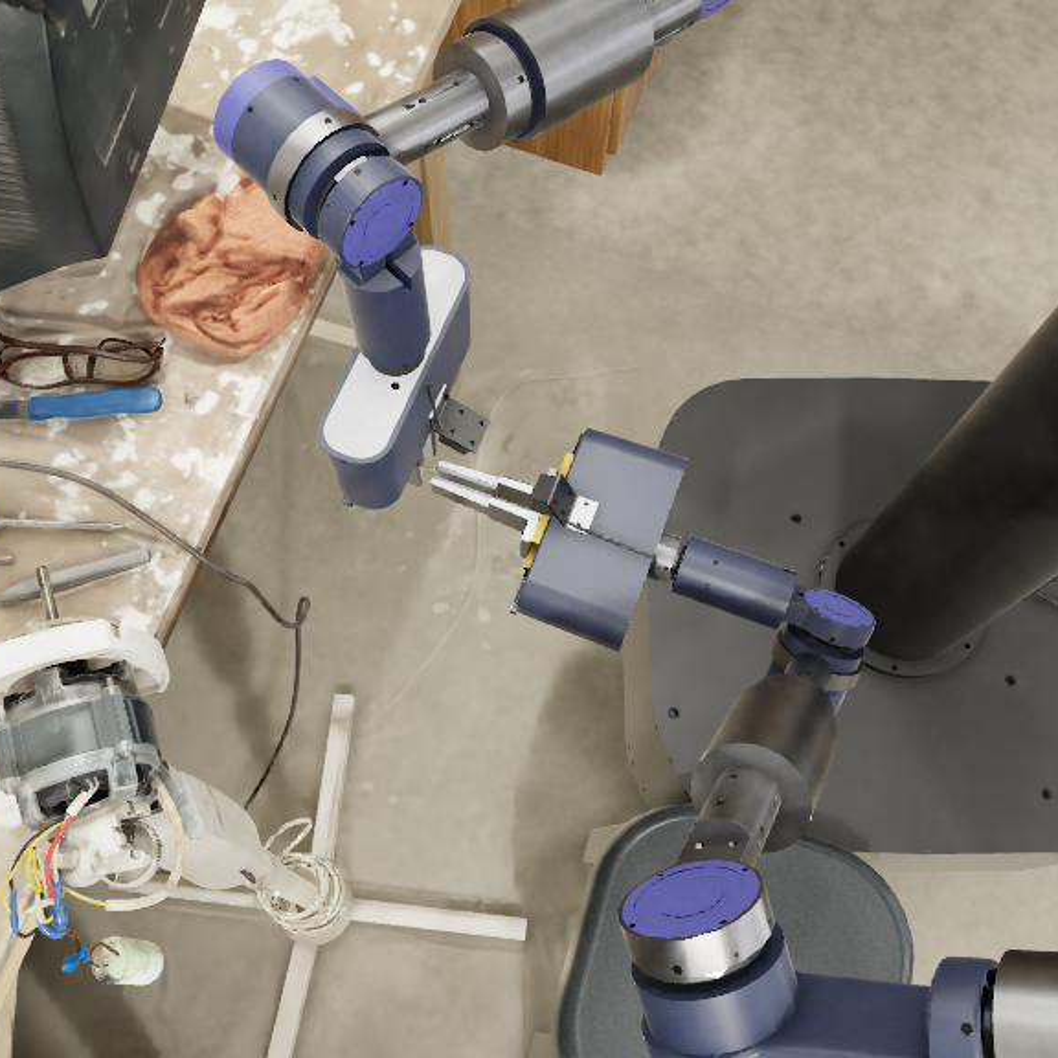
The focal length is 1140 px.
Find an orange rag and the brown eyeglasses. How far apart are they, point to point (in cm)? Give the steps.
Orange rag: at (263, 267), depth ≈ 96.9 cm
Brown eyeglasses: at (54, 364), depth ≈ 97.6 cm
Difference across the image ≈ 19.8 cm
Depth difference = 97.6 - 96.9 = 0.7 cm
Straight-line distance = √(difference across the image² + depth difference²) = √(19.8² + 0.7²) = 19.8 cm
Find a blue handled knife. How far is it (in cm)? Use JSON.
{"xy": [21, 408], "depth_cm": 96.0}
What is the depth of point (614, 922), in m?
1.141
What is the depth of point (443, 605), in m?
1.767
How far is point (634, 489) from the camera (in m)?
0.865
